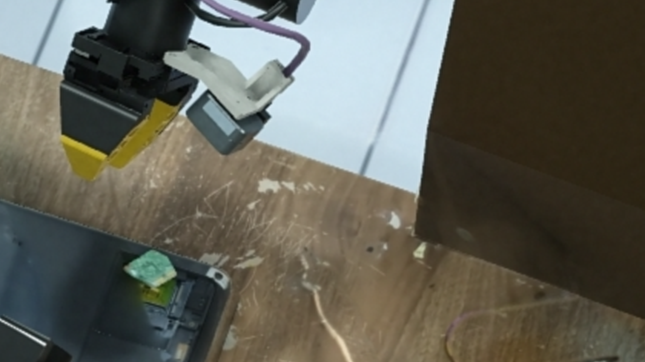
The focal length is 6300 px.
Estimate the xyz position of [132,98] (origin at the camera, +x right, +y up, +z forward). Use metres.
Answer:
(-0.127, 0.055, 4.220)

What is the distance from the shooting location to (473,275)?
4.482 meters

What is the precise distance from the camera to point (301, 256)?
447.5cm

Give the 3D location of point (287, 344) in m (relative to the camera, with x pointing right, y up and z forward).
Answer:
(-0.024, -0.115, 4.432)

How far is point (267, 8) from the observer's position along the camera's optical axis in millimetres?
4212

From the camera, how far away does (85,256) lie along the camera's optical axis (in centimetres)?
441.7

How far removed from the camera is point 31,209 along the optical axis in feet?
14.569

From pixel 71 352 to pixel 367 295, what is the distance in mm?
229

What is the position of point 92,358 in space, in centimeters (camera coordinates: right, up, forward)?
(-16.0, -12.3, 437.4)

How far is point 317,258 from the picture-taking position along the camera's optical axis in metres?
4.475

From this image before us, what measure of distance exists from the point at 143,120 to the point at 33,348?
26.0 cm

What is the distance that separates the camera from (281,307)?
4.449m

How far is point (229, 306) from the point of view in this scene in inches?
174.98

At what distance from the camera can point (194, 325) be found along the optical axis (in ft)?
14.431
